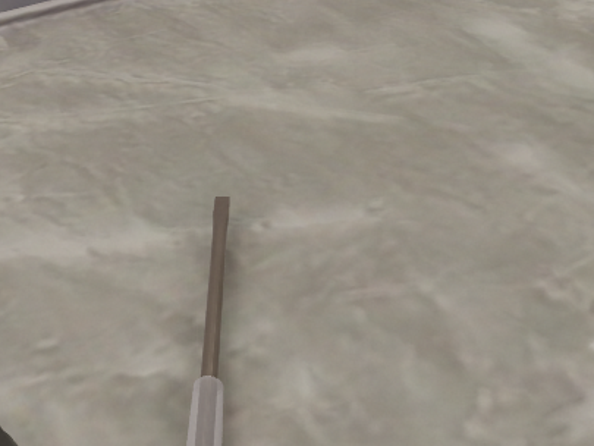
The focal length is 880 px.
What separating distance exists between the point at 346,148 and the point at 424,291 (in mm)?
50

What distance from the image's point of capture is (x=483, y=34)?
0.255 metres

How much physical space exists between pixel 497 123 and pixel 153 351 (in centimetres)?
10.8

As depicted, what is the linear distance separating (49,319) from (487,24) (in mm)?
163

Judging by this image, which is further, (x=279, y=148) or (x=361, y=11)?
(x=361, y=11)

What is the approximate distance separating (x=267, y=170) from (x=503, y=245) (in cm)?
5.3

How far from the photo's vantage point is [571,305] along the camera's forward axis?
6.51 inches

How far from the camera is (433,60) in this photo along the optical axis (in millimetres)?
242

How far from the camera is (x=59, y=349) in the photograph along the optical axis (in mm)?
151

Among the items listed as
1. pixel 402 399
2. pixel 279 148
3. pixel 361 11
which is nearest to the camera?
pixel 402 399

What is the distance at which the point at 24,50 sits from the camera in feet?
0.792

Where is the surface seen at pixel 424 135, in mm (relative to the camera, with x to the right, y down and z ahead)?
(30, -21, 211)

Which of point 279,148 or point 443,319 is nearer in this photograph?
point 443,319

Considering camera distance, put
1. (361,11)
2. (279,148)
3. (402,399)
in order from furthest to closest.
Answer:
1. (361,11)
2. (279,148)
3. (402,399)

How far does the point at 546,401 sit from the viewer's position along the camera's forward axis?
14.7 cm

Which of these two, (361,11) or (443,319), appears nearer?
(443,319)

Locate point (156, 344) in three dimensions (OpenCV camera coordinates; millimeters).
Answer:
(-25, 21, 153)

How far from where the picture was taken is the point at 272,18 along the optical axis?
0.858ft

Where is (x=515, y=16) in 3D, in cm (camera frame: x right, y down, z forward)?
(6.5, -6.1, 26.6)

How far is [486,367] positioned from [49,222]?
0.297 feet

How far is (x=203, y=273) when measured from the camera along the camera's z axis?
168 millimetres

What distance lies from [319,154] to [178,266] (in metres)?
0.050

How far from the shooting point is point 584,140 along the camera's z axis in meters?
0.211
